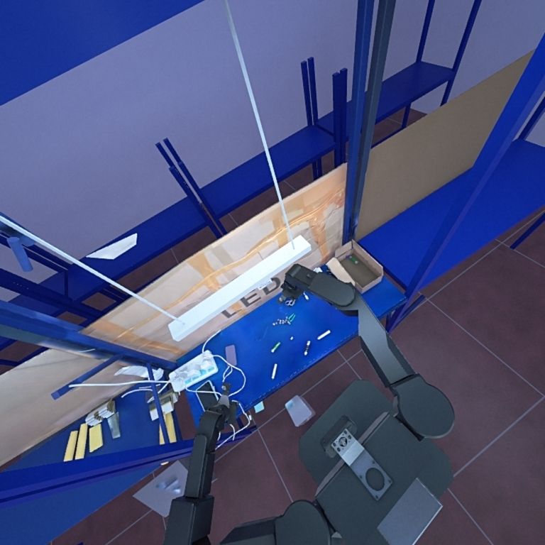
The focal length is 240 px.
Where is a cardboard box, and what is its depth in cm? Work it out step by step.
Position in the image: (347, 269)
Edge pixels: (335, 250), (373, 285)
Apparent size = √((373 − 335)² + (285 − 250)²) = 52 px
Actual size ≈ 25.0 cm
Depth = focal length × actual size / apparent size = 240 × 25.0 / 52 = 115.4 cm
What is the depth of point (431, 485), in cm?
117.4
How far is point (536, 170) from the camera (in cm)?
127.8
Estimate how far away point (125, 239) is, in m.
0.816
